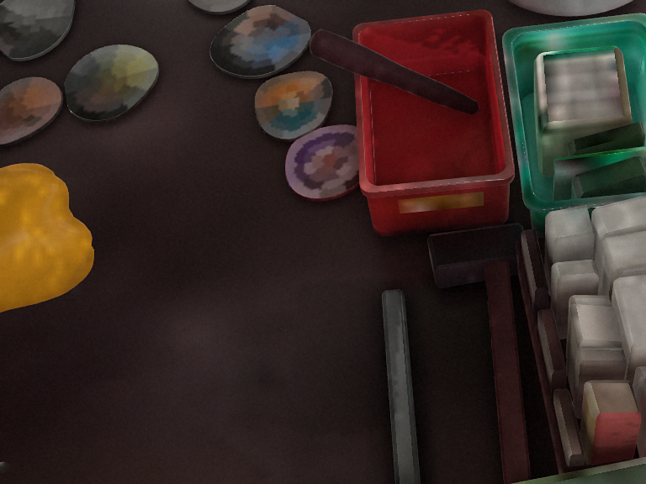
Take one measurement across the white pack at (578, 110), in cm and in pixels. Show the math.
Real size ≈ 5.7 cm
Edge pixels: (535, 115), (629, 106)
Size in the image = √((629 − 535)² + (115 − 106)²) = 94 px
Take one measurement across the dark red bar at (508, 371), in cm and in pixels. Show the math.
Real size ≈ 1.5 cm
Edge pixels: (493, 373), (519, 370)
Size in the image = √((519 − 493)² + (373 − 370)²) = 26 px
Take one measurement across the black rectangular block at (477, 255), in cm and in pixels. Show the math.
Real size ≈ 3.3 cm
Edge pixels: (474, 228), (481, 280)
Size in the image = √((481 − 474)² + (280 − 228)²) = 52 px
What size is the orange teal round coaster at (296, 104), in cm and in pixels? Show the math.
Real size ≈ 5.7 cm
Edge pixels: (255, 106), (331, 106)
Size in the image = 331 − 255 = 76 px
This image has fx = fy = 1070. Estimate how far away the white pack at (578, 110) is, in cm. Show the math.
Distance = focal length × real size / size in the image = 1070 × 5.7 / 94 = 64.9 cm
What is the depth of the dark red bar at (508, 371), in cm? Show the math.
Distance = focal length × real size / size in the image = 1070 × 1.5 / 26 = 61.7 cm
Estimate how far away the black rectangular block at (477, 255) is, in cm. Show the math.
Distance = focal length × real size / size in the image = 1070 × 3.3 / 52 = 67.9 cm
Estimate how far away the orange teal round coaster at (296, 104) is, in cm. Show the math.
Distance = focal length × real size / size in the image = 1070 × 5.7 / 76 = 80.2 cm
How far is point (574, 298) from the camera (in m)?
0.57
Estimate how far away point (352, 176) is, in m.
0.73
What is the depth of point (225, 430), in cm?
64.5
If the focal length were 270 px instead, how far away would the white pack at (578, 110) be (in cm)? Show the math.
Distance = focal length × real size / size in the image = 270 × 5.7 / 94 = 16.4 cm
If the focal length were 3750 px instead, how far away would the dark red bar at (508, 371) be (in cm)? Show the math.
Distance = focal length × real size / size in the image = 3750 × 1.5 / 26 = 216.3 cm
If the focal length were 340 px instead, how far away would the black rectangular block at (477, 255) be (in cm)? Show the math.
Distance = focal length × real size / size in the image = 340 × 3.3 / 52 = 21.6 cm
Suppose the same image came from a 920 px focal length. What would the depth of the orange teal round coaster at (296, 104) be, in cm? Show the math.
Distance = focal length × real size / size in the image = 920 × 5.7 / 76 = 69.0 cm
